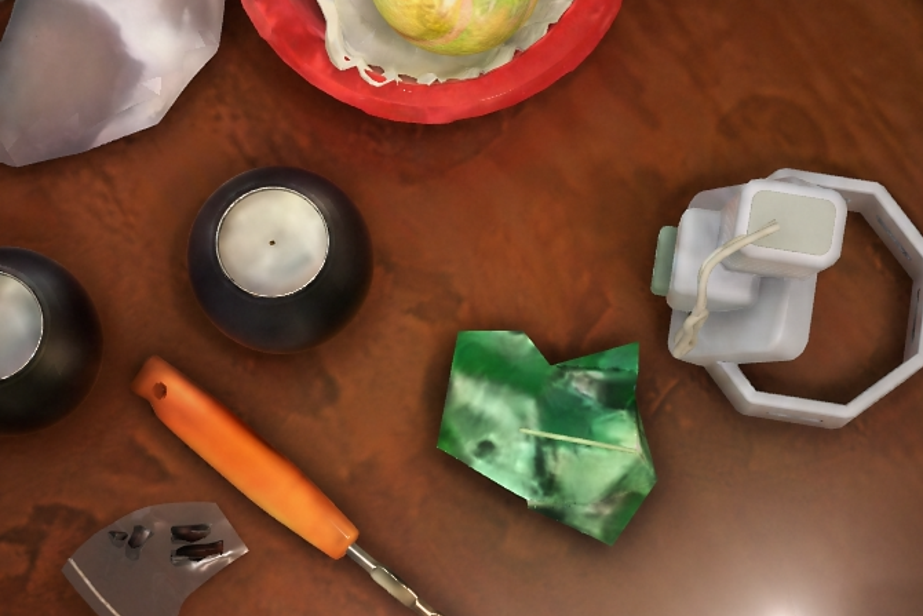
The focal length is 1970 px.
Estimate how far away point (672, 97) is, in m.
0.755
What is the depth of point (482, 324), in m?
0.738
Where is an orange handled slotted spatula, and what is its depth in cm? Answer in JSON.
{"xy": [241, 459], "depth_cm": 71.4}
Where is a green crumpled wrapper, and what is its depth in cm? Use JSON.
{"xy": [579, 409], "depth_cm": 71.6}
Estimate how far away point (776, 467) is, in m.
0.730
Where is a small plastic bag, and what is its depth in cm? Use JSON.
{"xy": [141, 586], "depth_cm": 70.2}
